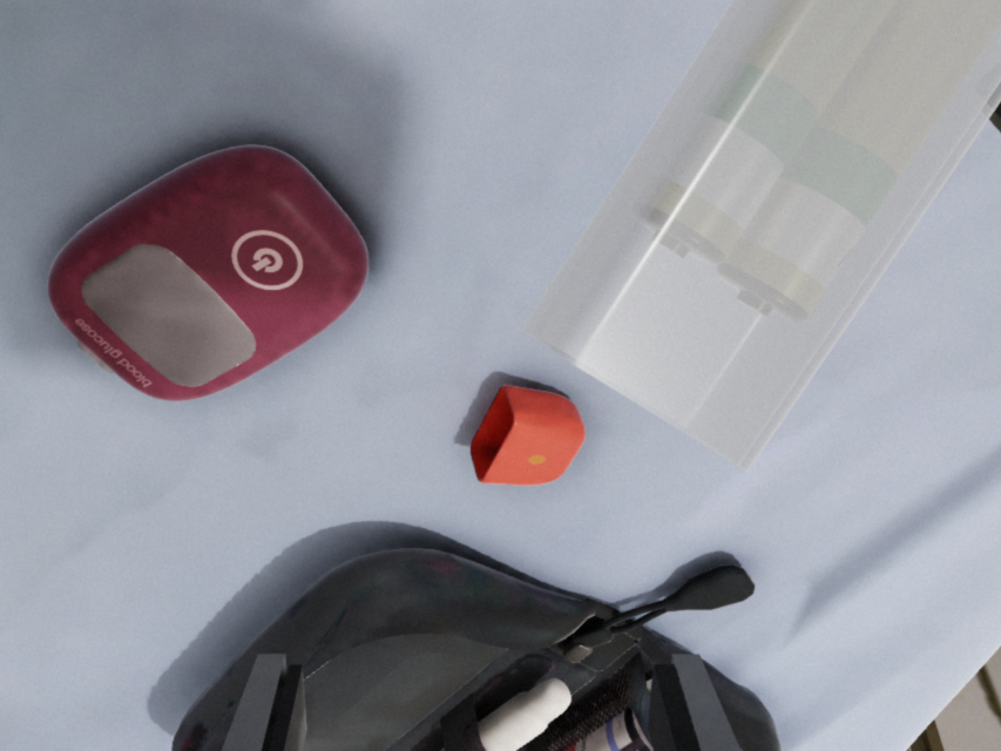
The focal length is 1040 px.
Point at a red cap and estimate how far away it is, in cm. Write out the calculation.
Location: (542, 444)
Edges: (476, 430), (580, 448)
Span in pixels = sqrt((580 - 476)^2 + (448 - 430)^2) = 106 px
True span ≈ 3.0 cm
Depth = focal length * true span / span in pixels = 1040 * 3.0 / 106 = 29.4 cm
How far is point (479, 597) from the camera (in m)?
0.317
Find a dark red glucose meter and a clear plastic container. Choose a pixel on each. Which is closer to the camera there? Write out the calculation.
Dark red glucose meter: pixel (228, 297), depth ≈ 25.5 cm
Clear plastic container: pixel (705, 325), depth ≈ 9.8 cm
Depths: 9.8 < 25.5
Answer: clear plastic container
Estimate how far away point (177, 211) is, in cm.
24.0
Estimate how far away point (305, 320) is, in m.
0.259
